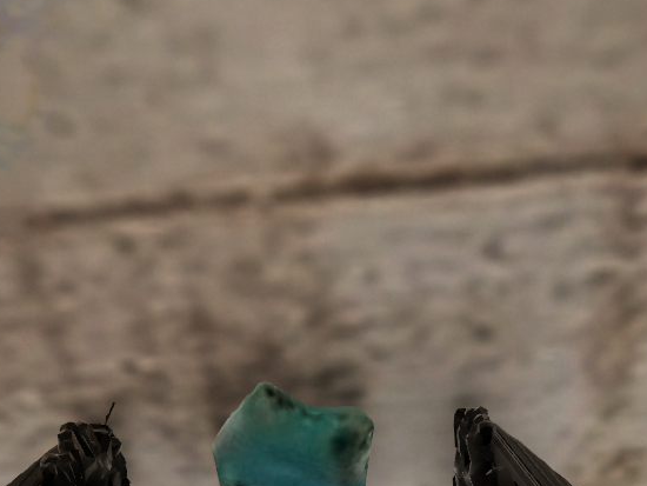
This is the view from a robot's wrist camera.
From the lens, pixel (294, 448) is about 9.0 cm away.
From the lens, pixel (275, 465) is about 9.0 cm away.
The z-distance from the camera to pixel (531, 484) is 7.6 cm.
The z-distance from the camera to pixel (369, 423) is 9.1 cm.
